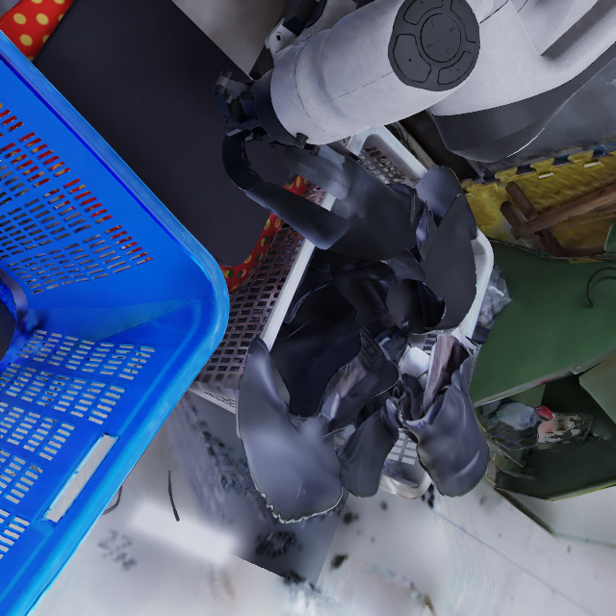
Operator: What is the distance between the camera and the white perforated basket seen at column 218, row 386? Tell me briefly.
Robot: Approximately 106.4 cm.
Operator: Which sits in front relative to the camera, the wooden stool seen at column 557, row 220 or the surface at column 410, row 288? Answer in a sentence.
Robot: That's the surface at column 410, row 288.
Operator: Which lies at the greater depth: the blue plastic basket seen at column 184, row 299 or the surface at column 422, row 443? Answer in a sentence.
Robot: That's the surface at column 422, row 443.
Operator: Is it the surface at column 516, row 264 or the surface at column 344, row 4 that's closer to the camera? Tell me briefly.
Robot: the surface at column 344, row 4
